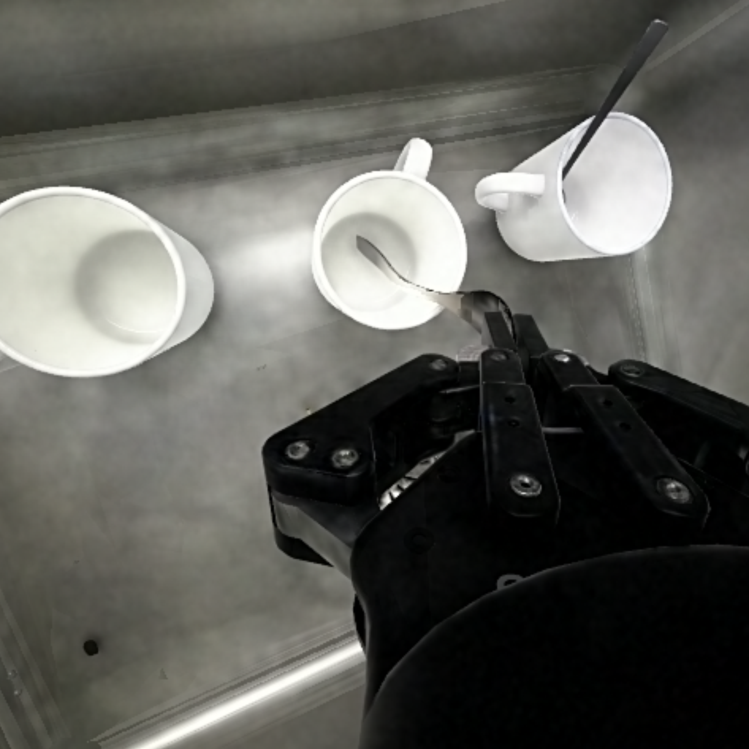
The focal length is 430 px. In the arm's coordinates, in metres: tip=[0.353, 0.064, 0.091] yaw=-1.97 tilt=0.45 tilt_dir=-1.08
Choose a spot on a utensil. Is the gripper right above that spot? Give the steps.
Utensil: at (648, 37)
Where the gripper would land: (410, 318)
Gap right in the image ≈ 0.062 m
Gap up in the image ≈ 0.127 m
Image right, in the arm's axes = (cos(yaw), sin(yaw)) = (cos(-1.97), sin(-1.97)) = (-0.389, -0.921)
Image up, in the arm's axes = (-sin(yaw), cos(yaw)) = (0.921, -0.389)
Move = gap right * image right + gap up * image up = 0.062 * (-0.389, -0.921) + 0.127 * (0.921, -0.389) = (0.093, -0.107) m
Goal = tip + move = (0.353, 0.064) + (0.093, -0.107) = (0.446, -0.043) m
Length of the move = sqrt(0.093^2 + (-0.107)^2) = 0.142 m
Lined up (within 0.02 m)? 0.142 >= 0.02, so no
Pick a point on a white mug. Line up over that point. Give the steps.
White mug: at (24, 260)
Where the gripper would land: (410, 318)
Gap right in the image ≈ -0.196 m
Gap up in the image ≈ 0.025 m
Image right, in the arm's axes = (cos(yaw), sin(yaw)) = (cos(-1.97), sin(-1.97)) = (-0.389, -0.921)
Image up, in the arm's axes = (-sin(yaw), cos(yaw)) = (0.921, -0.389)
Move = gap right * image right + gap up * image up = -0.196 * (-0.389, -0.921) + 0.025 * (0.921, -0.389) = (0.099, 0.171) m
Goal = tip + move = (0.353, 0.064) + (0.099, 0.171) = (0.452, 0.235) m
Length of the move = sqrt(0.099^2 + 0.171^2) = 0.198 m
Lined up before moving (within 0.02 m)? 0.198 >= 0.02, so no
